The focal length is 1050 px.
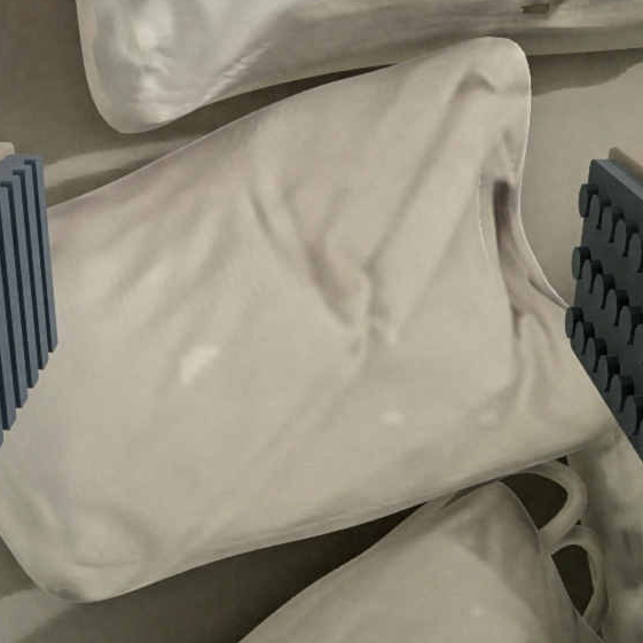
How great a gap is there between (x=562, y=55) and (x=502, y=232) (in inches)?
3.31

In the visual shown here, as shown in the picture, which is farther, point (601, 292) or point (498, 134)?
point (498, 134)

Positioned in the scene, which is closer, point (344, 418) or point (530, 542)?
point (344, 418)

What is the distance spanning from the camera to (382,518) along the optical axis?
0.286 metres

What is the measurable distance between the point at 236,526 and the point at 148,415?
29 mm

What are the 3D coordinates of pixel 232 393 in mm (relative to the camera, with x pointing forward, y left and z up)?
(208, 18, -14)

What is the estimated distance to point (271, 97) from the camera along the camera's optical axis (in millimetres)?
286

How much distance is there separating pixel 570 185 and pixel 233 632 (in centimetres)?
15.4

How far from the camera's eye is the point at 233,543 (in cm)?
21.9

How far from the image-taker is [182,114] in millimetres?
236

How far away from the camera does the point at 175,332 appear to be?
21.0 centimetres

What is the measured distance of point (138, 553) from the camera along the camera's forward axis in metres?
0.214

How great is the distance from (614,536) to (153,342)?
0.393ft

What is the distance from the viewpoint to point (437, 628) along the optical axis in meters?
0.216

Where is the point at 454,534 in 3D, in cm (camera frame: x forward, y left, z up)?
(23.0, -2.9, -4.7)

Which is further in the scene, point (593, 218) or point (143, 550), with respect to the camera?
point (143, 550)

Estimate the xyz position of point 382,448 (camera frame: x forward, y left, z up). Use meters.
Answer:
(0.214, -0.012, -0.026)

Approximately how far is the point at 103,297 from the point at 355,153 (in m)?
0.060

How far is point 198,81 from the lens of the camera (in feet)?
0.745

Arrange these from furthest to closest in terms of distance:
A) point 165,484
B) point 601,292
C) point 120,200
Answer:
point 120,200
point 165,484
point 601,292

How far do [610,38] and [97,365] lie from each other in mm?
150

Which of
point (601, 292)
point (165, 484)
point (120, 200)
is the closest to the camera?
point (601, 292)

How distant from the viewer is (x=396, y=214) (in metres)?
0.214
